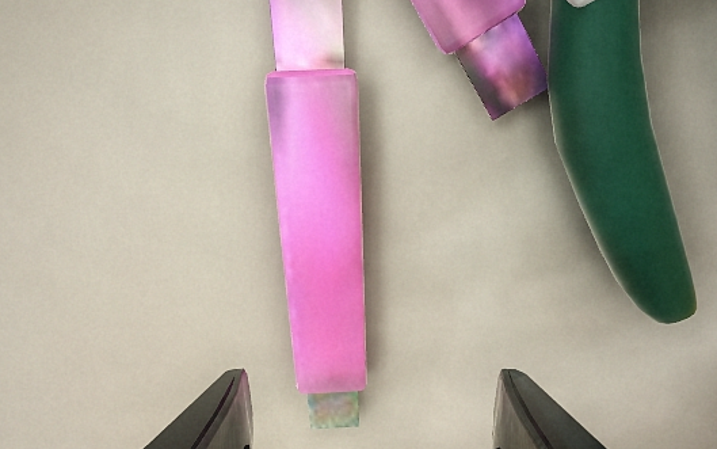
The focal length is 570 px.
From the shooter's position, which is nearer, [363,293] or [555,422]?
[555,422]

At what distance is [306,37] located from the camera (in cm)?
8.7

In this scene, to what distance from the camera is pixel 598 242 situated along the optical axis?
10.0 centimetres

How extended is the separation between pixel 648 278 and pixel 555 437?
0.039 m

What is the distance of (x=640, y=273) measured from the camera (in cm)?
9.7

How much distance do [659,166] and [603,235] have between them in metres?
0.014

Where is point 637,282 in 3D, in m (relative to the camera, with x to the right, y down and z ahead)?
(0.049, 0.010, 0.099)

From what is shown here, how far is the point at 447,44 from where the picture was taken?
0.086 m

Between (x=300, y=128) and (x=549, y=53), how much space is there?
0.041 metres

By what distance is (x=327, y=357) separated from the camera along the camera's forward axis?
11.6 cm

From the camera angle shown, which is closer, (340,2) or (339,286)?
(340,2)

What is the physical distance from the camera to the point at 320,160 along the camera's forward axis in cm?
9.5

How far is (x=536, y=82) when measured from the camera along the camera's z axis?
9.2 centimetres

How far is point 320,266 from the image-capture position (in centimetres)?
10.5

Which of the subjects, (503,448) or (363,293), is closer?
(503,448)

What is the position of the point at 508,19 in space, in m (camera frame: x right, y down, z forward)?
(0.023, -0.032, 0.087)

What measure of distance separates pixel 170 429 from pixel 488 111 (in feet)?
0.222
